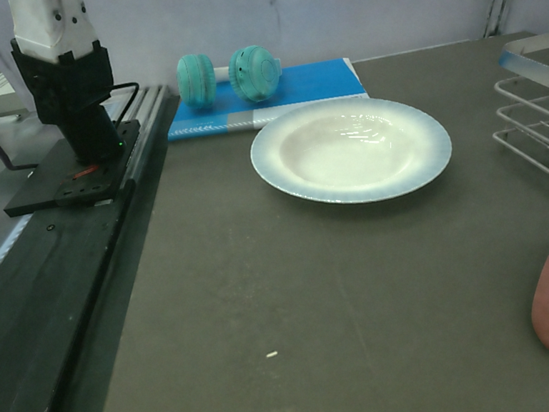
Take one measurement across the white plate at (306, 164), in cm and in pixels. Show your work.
Real span: about 20.7 cm
Edges: (251, 150), (451, 150)
Span in the image = 451 - 251 = 200 px
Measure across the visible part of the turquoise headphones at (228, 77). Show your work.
Real span: about 16.6 cm
Edges: (178, 85), (281, 70)
Span in the image = sqrt((281 - 178)^2 + (85 - 70)^2) = 104 px
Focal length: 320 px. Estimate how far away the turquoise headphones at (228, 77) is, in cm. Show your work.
Distance = focal length * real span / span in the image = 320 * 16.6 / 104 = 51.1 cm
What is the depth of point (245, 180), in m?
0.393
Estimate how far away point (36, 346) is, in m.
0.256
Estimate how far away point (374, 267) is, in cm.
27.1
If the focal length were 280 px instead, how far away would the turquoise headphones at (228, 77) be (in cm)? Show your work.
Distance = focal length * real span / span in the image = 280 * 16.6 / 104 = 44.7 cm
